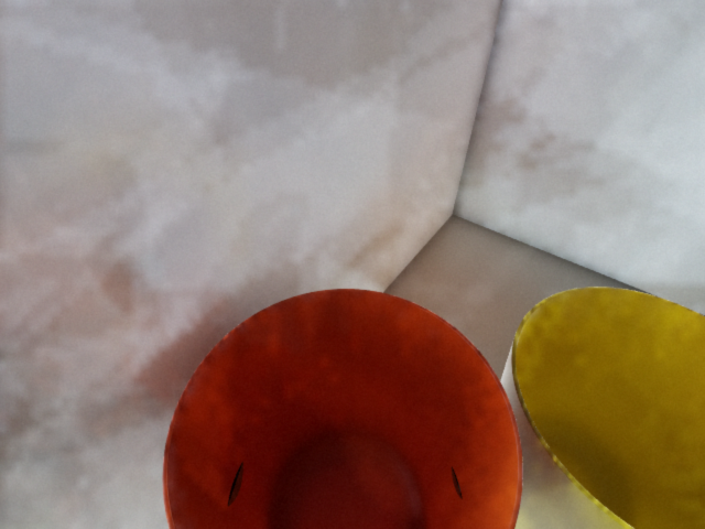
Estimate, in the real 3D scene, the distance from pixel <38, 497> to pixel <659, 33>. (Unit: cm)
~27.5cm.
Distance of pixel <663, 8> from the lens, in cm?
~16.7cm.
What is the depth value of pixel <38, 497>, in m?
~0.094m.
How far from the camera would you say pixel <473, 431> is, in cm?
~10.7cm.
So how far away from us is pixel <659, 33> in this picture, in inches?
~6.8in.
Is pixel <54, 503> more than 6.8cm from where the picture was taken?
Yes.
